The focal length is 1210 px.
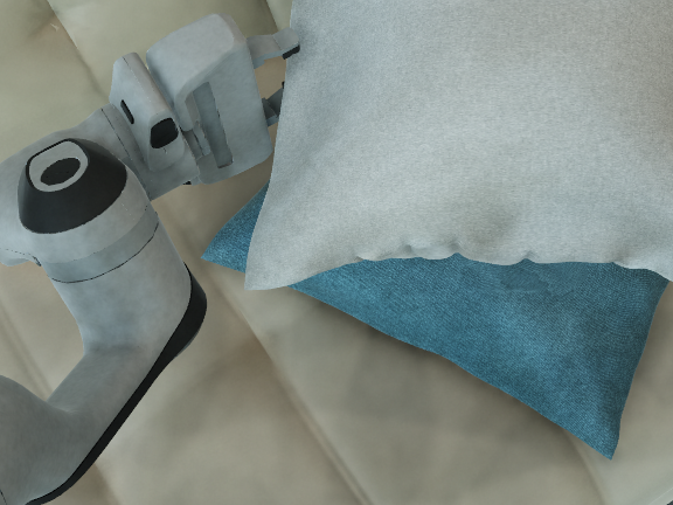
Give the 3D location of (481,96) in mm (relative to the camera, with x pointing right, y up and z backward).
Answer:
(110, 118, -915)

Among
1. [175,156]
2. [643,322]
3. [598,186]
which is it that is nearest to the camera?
[598,186]

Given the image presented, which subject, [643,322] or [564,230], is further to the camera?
[643,322]

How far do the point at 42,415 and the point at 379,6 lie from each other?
0.43m

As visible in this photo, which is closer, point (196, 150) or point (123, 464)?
point (196, 150)

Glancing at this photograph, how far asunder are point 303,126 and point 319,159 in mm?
55

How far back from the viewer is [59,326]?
1209 mm

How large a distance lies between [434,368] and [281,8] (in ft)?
1.42

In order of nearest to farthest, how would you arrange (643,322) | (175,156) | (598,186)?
(598,186), (175,156), (643,322)

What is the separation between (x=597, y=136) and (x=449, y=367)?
33.5cm

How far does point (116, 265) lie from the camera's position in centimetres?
90.4

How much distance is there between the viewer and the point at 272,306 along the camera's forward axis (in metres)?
1.20

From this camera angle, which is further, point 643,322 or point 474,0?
point 643,322

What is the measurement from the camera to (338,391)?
115.7 centimetres

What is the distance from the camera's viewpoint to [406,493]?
1.12 m

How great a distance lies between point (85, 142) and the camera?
94.1cm

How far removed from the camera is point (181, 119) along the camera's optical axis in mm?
962

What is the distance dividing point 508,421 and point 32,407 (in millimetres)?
515

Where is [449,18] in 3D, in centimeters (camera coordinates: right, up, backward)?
(8.8, 18.3, -94.4)

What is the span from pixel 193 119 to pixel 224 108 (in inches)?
1.44

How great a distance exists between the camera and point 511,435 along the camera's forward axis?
1.14 metres

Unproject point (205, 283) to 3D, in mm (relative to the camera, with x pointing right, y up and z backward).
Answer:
(-131, -31, -1212)

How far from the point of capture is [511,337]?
108.2 cm
